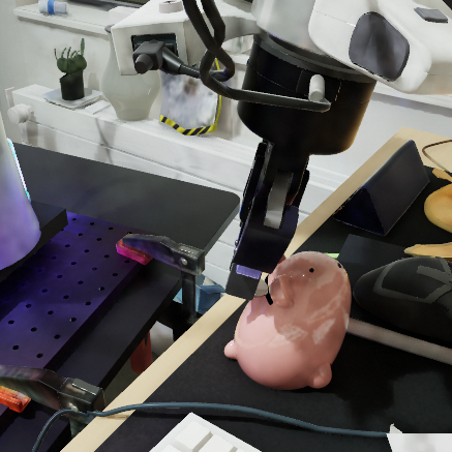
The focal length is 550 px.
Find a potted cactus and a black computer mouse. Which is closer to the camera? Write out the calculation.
Potted cactus: at (73, 79), depth ≈ 138.6 cm
Black computer mouse: at (417, 304), depth ≈ 44.9 cm
Depths: 44.9 < 138.6
Answer: black computer mouse
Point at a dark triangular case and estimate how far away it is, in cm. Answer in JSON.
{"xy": [394, 190], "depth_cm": 65.0}
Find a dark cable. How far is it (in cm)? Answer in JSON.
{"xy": [353, 432], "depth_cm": 39.6}
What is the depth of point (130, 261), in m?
0.601
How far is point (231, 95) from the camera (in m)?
0.223
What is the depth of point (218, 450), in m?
0.350
